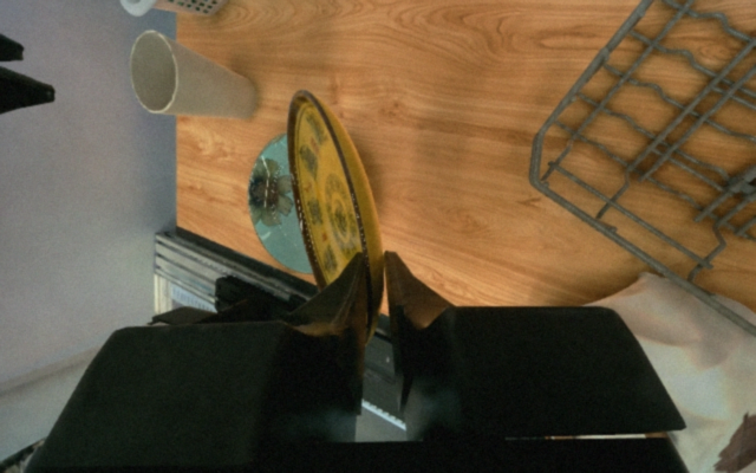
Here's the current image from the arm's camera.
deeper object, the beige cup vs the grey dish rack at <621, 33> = beige cup
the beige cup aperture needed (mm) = 82
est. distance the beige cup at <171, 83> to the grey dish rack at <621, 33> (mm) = 487
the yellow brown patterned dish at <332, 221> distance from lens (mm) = 204
